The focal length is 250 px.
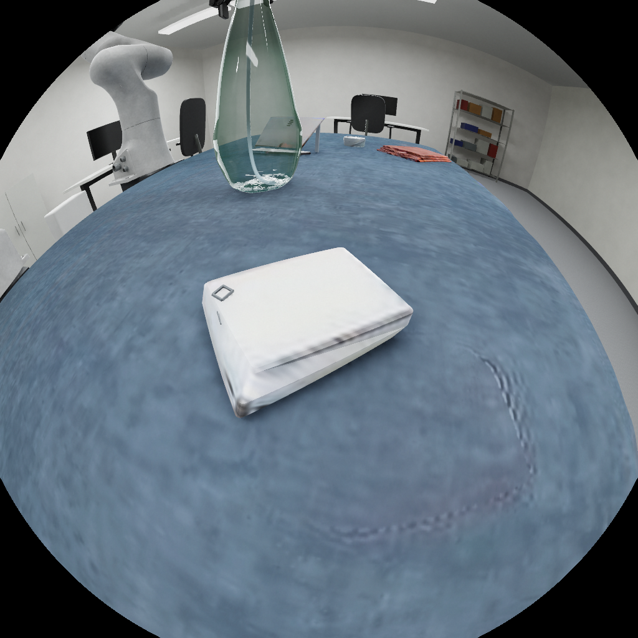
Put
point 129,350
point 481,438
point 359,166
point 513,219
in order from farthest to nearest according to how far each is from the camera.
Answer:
point 359,166 → point 513,219 → point 129,350 → point 481,438

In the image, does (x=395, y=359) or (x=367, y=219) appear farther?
(x=367, y=219)

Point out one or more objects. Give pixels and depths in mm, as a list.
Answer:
- reddish folded cloth (414, 151): 424 mm
- white box (262, 354): 76 mm
- green bottle (264, 107): 157 mm

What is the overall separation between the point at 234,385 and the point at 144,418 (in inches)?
1.84

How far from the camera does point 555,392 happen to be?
0.081 metres

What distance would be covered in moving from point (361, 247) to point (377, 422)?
11.4 centimetres

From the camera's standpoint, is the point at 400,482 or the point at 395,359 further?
the point at 395,359

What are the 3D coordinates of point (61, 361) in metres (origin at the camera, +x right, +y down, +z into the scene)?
(-0.158, 0.026, 0.089)

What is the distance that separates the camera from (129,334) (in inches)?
4.16

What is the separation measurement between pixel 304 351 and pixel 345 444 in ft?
0.116

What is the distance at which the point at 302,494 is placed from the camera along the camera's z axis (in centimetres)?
6.4

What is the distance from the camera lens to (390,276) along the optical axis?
0.136 metres

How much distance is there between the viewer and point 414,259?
14.9 cm

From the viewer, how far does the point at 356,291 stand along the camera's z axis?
9.6 centimetres

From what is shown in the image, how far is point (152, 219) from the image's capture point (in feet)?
0.688

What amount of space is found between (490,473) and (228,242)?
0.198 metres

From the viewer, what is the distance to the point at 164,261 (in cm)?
15.0

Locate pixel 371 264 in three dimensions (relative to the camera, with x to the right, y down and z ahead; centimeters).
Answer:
(3.1, -3.3, 14.3)
